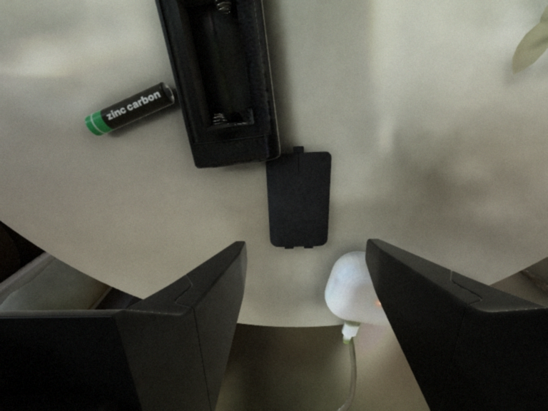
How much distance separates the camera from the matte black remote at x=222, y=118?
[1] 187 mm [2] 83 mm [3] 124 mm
3
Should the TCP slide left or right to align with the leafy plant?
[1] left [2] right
2
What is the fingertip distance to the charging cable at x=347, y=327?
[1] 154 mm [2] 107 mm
2
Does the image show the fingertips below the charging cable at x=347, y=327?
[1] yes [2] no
2
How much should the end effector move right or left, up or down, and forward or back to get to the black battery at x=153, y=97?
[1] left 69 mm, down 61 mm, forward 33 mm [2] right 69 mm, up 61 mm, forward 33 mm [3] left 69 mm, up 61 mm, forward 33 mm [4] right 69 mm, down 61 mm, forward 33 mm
3
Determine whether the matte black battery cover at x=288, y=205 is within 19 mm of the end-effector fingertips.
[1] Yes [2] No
2
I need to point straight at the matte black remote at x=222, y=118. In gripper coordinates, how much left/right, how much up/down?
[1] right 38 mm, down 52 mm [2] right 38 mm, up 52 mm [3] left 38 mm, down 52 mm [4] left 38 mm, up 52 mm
4
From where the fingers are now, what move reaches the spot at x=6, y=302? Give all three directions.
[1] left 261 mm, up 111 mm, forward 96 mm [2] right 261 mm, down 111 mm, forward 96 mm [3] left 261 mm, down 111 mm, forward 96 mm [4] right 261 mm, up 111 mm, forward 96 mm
3
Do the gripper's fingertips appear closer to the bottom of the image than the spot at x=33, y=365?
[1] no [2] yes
1
